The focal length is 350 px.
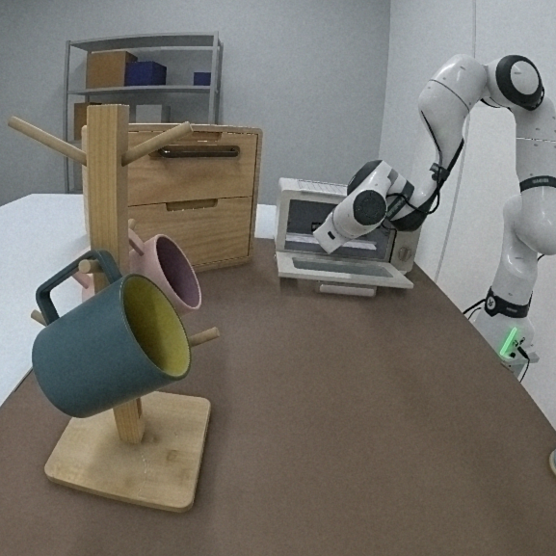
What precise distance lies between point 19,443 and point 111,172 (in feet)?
1.081

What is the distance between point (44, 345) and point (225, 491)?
0.759 feet

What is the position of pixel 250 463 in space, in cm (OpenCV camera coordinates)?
(-2.6, 20.4, 34.9)

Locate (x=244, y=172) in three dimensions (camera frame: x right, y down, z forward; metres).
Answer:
(-0.072, -0.233, 0.757)

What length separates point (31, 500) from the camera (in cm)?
23.9

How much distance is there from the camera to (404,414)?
0.443 meters

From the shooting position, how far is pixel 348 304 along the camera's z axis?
2.389 feet

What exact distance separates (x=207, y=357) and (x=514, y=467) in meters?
0.472

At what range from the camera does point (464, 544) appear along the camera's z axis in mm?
258

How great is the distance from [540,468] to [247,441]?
40.4cm

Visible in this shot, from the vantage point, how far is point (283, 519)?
28.9 centimetres

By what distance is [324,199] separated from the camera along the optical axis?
0.843 meters

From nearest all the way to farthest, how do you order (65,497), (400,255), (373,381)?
(65,497) → (373,381) → (400,255)

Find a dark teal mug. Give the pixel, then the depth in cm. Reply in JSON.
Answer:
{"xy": [132, 359], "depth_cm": 18.9}

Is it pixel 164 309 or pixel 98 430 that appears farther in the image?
pixel 98 430

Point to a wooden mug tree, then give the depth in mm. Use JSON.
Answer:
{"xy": [131, 466], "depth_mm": 303}

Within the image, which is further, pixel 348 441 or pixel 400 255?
pixel 400 255

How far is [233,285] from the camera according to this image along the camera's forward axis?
0.745 meters

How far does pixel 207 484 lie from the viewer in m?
0.316
